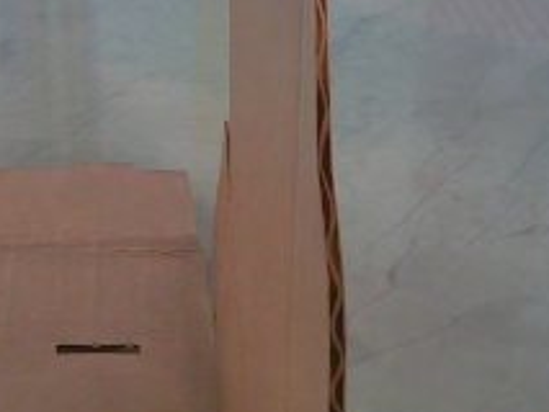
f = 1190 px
Q: I'd like the distance from the camera to the point at (x=403, y=42).
A: 48.2 cm
Q: Report the depth value at the point at (x=3, y=39).
A: 47.4 cm
Q: how far away is the point at (x=480, y=130) from the camera in this shot
A: 40.7 cm
Q: Guess how far the point at (x=385, y=109) is from the lens.
A: 42.1 cm
Q: How long would a straight line from the point at (x=91, y=104) to the point at (x=3, y=39) be?
A: 7.8 cm
Q: Is the distance from the camera to the point at (x=91, y=104) greater than the distance to the point at (x=81, y=209)?
A: yep
